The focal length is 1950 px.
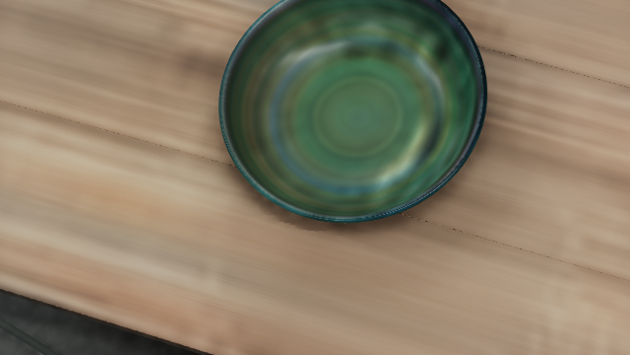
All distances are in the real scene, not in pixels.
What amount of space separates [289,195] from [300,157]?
4.2 cm

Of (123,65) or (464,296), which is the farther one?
(123,65)

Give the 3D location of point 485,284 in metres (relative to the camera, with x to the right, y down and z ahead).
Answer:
(0.129, 0.081, 1.475)

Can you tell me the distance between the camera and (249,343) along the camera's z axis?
1.485 metres

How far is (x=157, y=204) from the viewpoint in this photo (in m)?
1.537

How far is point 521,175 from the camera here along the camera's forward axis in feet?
4.928

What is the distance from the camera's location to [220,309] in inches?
58.98

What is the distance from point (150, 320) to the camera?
1.503 metres

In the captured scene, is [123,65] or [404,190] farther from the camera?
[123,65]

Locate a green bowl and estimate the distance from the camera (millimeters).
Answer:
[342, 68], 1545 millimeters

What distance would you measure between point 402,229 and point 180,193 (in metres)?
0.179

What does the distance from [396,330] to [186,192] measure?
20.3cm

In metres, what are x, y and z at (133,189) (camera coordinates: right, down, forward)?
(-0.144, 0.010, 1.544)

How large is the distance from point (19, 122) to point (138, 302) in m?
0.187

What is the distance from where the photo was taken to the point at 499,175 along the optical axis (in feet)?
4.937

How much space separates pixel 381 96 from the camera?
1.533 meters

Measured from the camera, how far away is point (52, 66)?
1.593 metres
